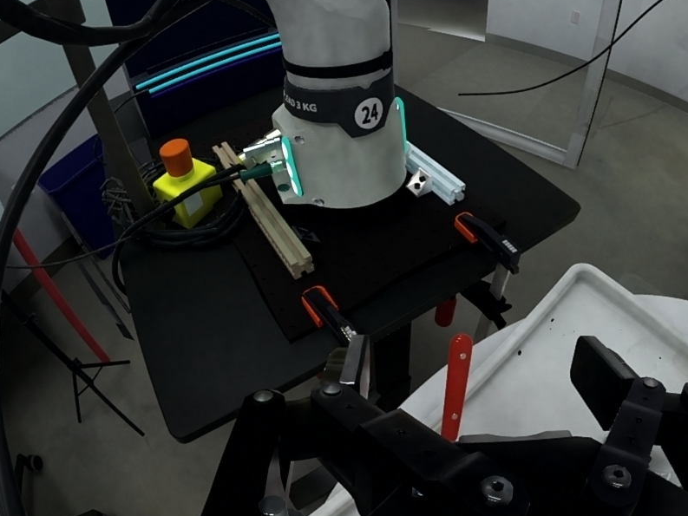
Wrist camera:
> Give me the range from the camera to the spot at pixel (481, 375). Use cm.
39.5 cm
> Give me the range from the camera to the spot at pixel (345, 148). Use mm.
414 mm
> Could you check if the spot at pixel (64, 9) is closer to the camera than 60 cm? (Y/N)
Y
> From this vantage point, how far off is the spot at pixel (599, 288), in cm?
46.7 cm
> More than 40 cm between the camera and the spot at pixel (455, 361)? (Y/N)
N
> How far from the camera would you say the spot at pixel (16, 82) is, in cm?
117.3 cm
